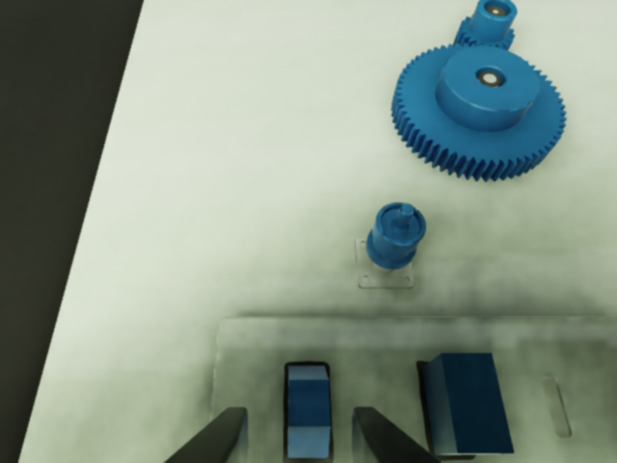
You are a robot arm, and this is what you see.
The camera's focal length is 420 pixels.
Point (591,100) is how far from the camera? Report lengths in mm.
177 mm, roughly.
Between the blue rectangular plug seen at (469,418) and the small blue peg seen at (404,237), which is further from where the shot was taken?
The small blue peg is the more distant one.
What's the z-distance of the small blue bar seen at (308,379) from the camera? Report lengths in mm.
Looks like 97 mm.
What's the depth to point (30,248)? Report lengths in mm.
Looks like 144 mm.
